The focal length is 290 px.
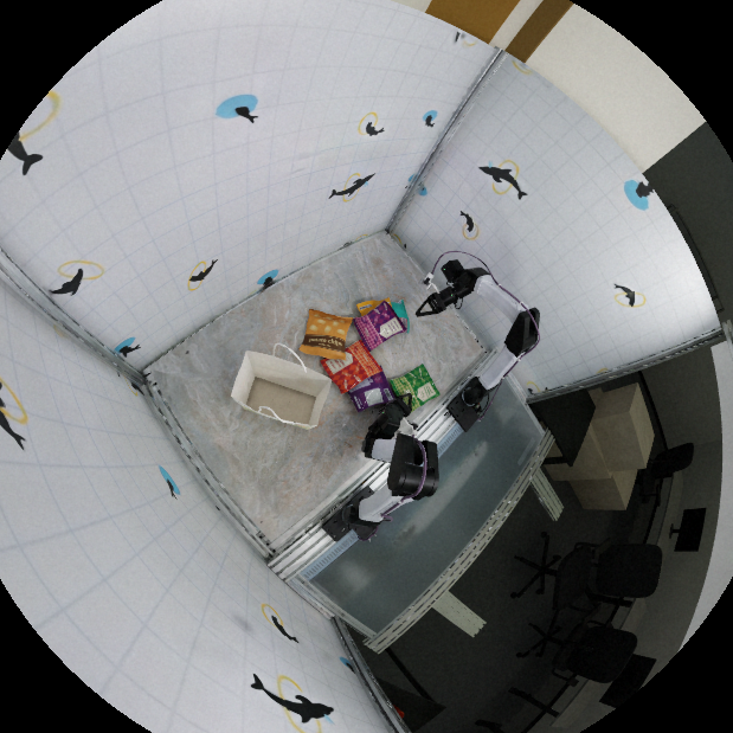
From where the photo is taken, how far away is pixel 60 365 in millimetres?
314

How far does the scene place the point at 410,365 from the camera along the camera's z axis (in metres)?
1.06

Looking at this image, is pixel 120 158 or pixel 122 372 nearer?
pixel 120 158

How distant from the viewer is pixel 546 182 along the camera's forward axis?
0.65m

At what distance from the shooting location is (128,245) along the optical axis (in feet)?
1.32

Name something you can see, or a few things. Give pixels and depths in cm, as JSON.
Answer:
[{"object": "green candy bag", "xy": [426, 390], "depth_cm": 102.5}, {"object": "orange snack bag", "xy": [322, 335], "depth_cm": 94.5}, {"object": "purple candy bag", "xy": [371, 392], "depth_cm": 94.0}, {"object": "paper bag", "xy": [284, 393], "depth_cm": 88.5}]

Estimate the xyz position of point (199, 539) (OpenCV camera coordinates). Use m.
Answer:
(-0.354, 0.365, 0.468)

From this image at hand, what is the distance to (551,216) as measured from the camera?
708mm

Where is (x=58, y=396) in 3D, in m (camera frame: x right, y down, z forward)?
(-0.487, 0.045, 0.271)

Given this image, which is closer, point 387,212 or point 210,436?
point 210,436

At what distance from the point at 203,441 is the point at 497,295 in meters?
0.98

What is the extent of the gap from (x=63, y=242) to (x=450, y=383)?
1211mm

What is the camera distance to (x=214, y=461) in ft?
2.49

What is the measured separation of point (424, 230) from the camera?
3.744ft

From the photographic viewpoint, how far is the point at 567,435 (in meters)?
1.25

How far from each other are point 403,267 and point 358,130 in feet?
2.19

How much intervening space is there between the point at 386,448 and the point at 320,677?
0.56m

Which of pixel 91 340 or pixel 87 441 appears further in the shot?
pixel 91 340
